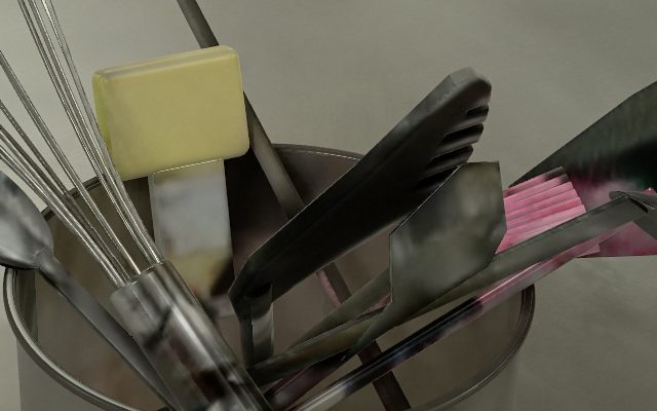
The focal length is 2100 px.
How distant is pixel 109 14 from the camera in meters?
0.996

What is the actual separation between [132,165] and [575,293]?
8.64 inches

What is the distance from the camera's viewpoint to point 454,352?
0.682 m

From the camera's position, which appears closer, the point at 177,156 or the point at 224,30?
the point at 177,156

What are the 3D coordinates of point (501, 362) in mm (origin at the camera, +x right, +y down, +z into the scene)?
(48, 43, 579)

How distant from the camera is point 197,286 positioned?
668mm

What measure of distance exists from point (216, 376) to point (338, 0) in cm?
43.2

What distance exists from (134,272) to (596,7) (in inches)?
17.47

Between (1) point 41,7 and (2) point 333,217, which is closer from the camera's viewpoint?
(2) point 333,217

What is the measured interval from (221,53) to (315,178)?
0.178ft

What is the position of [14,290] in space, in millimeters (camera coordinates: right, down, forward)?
(-90, 24, 603)

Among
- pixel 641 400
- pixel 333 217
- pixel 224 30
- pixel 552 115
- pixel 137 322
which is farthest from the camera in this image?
pixel 224 30

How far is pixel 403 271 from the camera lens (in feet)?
1.837

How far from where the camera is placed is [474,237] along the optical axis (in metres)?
0.567

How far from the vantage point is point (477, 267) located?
1.861 ft

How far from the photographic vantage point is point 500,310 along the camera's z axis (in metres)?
0.645

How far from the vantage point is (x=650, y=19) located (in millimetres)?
1005
